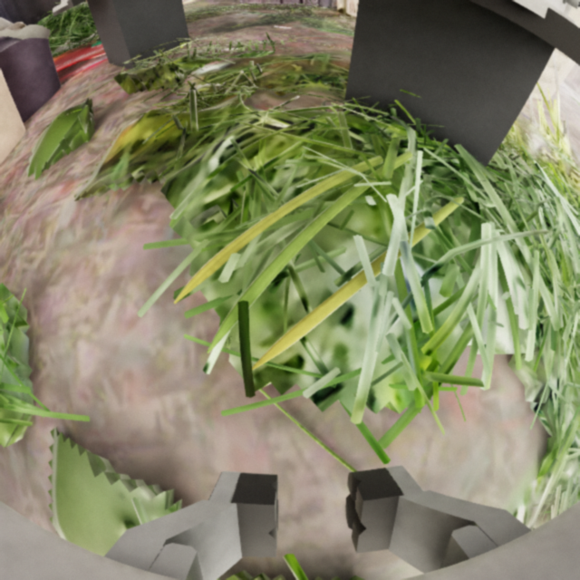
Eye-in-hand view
the spot at x=555, y=315 alignment move from the gripper axis ... 15.2cm to the right and 4.6cm up
tool tip to the spot at x=330, y=318 ... 9.6cm
gripper advance to level with the spot at x=18, y=399 ... 8.0cm
depth to the spot at x=555, y=315 ... 12.0cm
